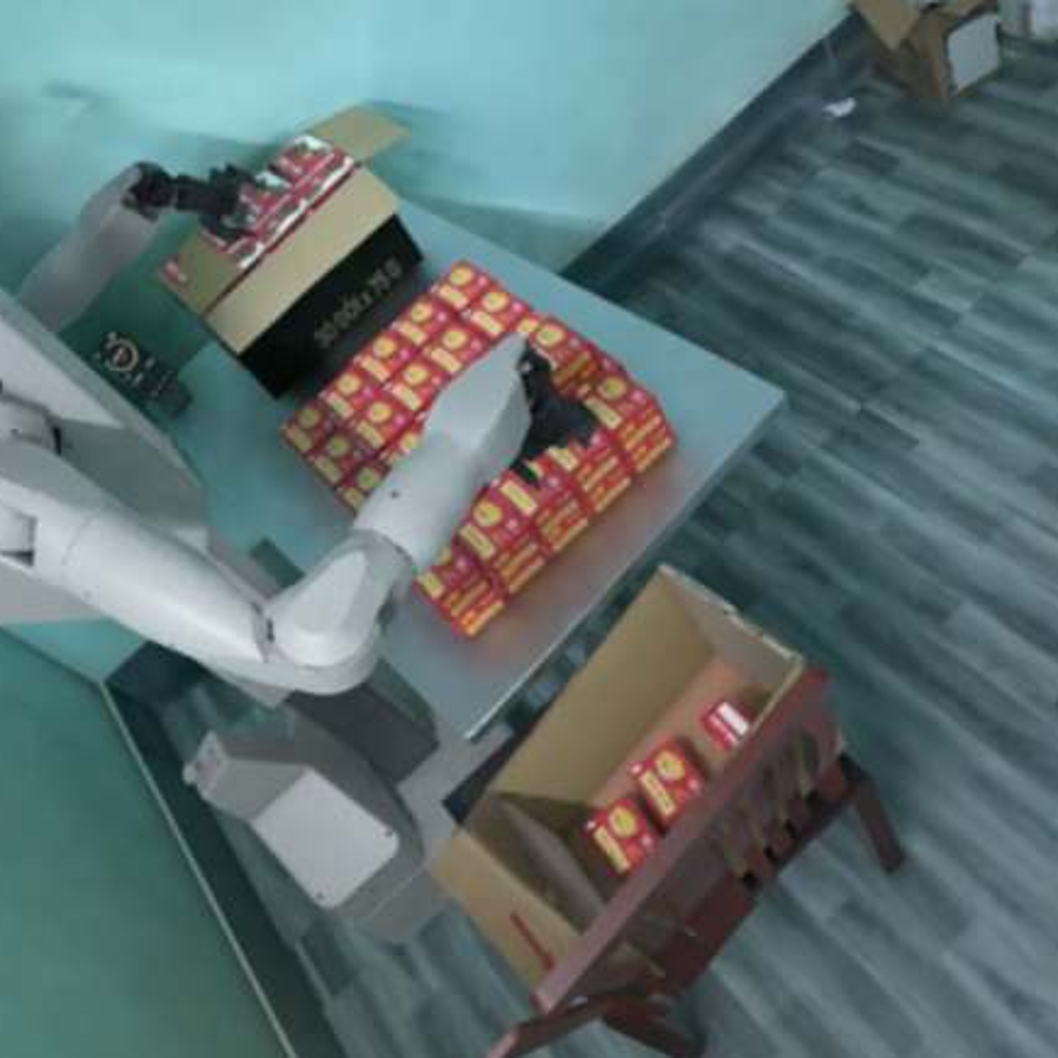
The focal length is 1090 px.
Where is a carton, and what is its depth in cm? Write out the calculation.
Position in the image: (930, 54)
Edges: (855, 9), (1001, 42)
Size in the image = √((1001 - 855)² + (42 - 9)²) = 150 px
Real size ≈ 38.0 cm
Depth = focal length × real size / size in the image = 1090 × 38.0 / 150 = 276.1 cm
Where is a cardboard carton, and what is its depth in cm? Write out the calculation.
Position in the image: (337, 237)
Edges: (214, 338), (378, 178)
Size in the image = √((378 - 214)² + (338 - 178)²) = 229 px
Real size ≈ 43.4 cm
Depth = focal length × real size / size in the image = 1090 × 43.4 / 229 = 206.6 cm
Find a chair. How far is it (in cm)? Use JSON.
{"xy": [700, 905], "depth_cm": 155.3}
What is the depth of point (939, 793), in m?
2.082
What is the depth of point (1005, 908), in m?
1.939
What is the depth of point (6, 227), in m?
2.114
